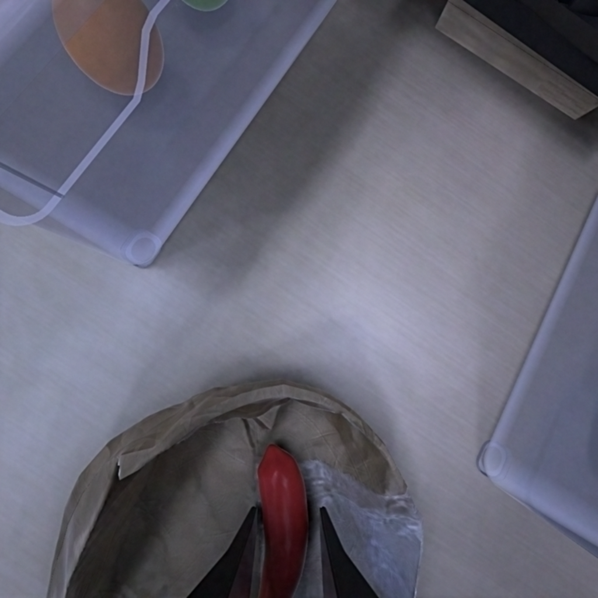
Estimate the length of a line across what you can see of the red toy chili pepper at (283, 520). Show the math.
Actual size ≈ 2.1 cm
Endpoints: (263, 521), (308, 520)
Size in the image = √((308 − 263)² + (521 − 520)²) = 45 px
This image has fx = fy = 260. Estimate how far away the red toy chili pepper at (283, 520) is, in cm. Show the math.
Depth = focal length × actual size ÷ size in the image = 260 × 2.1 ÷ 45 = 12.1 cm
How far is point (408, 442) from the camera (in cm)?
14.9
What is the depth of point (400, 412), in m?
0.151
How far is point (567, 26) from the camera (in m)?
0.136
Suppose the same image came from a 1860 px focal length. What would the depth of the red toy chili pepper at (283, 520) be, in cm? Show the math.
Depth = focal length × actual size ÷ size in the image = 1860 × 2.1 ÷ 45 = 86.8 cm
